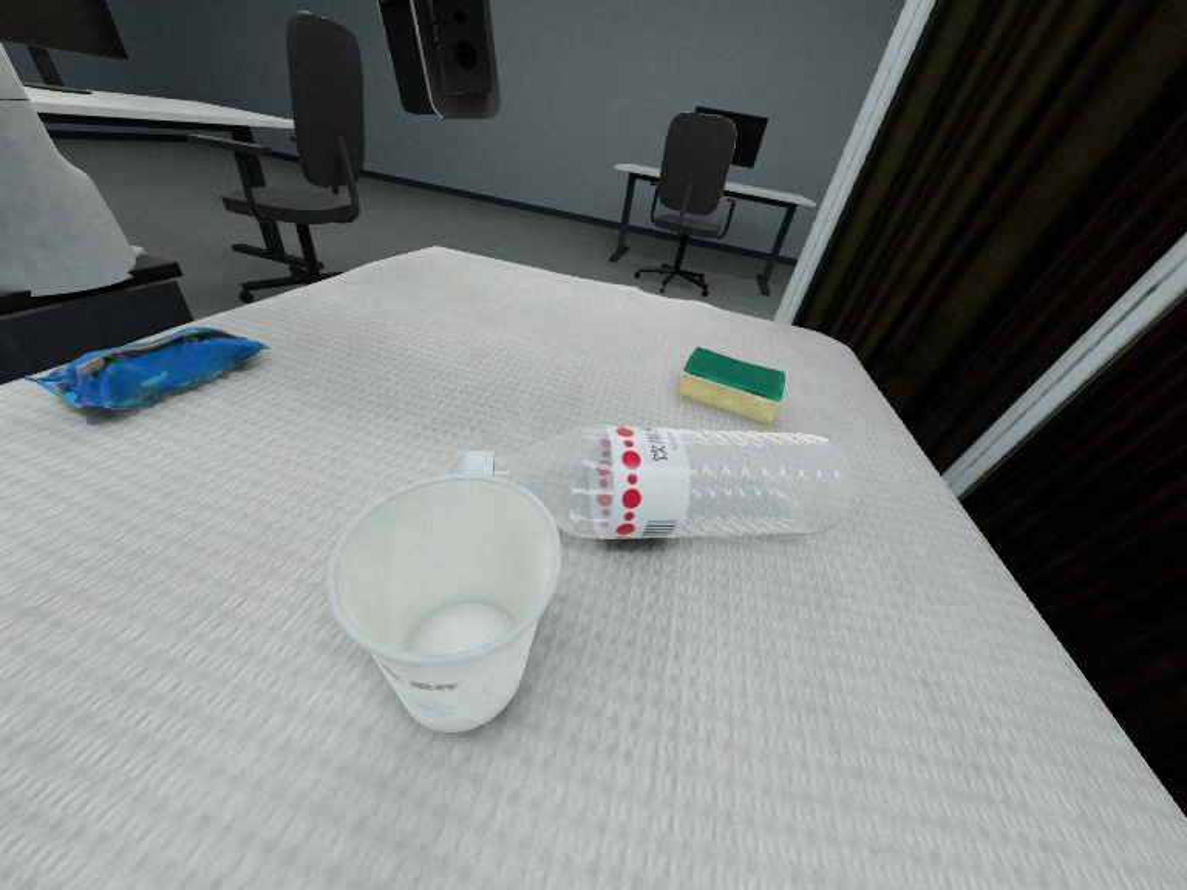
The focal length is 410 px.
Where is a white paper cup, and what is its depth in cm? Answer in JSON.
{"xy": [455, 659], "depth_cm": 10.6}
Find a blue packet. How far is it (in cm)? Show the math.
Pixel: (210, 346)
Endpoints: (141, 343), (155, 396)
Span in pixels = √((155 - 141)² + (396 - 343)²) = 55 px
True span ≈ 3.9 cm
Depth = focal length · true span / span in pixels = 410 · 3.9 / 55 = 29.1 cm
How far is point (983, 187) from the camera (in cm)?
59.9
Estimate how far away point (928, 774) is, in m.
0.174
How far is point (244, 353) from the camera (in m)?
0.333
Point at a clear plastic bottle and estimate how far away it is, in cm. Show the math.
Pixel: (632, 478)
Endpoints: (673, 428), (673, 537)
Span in pixels = 537 - 428 = 109 px
True span ≈ 6.1 cm
Depth = focal length · true span / span in pixels = 410 · 6.1 / 109 = 22.9 cm
